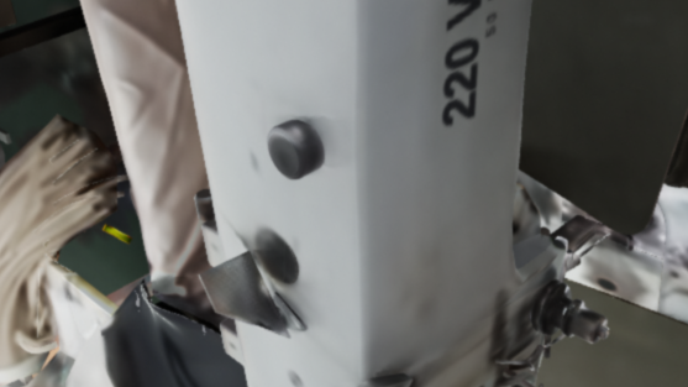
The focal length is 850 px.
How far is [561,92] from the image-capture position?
1.160 ft

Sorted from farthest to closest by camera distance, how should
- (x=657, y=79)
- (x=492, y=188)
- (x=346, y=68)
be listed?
1. (x=657, y=79)
2. (x=492, y=188)
3. (x=346, y=68)

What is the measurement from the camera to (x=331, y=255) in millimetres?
276

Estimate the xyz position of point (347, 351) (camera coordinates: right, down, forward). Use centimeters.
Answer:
(0.1, 5.4, 29.3)

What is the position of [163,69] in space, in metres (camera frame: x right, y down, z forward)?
(-0.220, -0.151, 1.021)

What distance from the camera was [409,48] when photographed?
0.794 feet

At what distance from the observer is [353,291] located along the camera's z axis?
280 mm

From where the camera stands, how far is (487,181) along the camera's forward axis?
0.968 ft

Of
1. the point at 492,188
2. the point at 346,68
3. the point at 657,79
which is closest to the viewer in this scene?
the point at 346,68

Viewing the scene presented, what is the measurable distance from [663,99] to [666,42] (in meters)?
0.022

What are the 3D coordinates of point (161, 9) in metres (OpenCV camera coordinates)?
(-0.217, -0.219, 0.993)

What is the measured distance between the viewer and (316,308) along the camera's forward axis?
292 mm

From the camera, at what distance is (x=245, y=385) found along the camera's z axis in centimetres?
102.0

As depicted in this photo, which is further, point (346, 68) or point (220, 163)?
point (220, 163)

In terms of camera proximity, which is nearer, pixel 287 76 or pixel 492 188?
pixel 287 76

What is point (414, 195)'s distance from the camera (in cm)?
27.3

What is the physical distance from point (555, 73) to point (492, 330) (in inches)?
4.27

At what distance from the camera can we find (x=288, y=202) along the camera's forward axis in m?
0.275

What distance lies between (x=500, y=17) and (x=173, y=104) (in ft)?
2.702

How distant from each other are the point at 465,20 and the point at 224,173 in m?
0.104

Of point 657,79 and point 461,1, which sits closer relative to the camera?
point 461,1

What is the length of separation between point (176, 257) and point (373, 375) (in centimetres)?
87.4

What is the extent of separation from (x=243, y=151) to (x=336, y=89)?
0.174ft
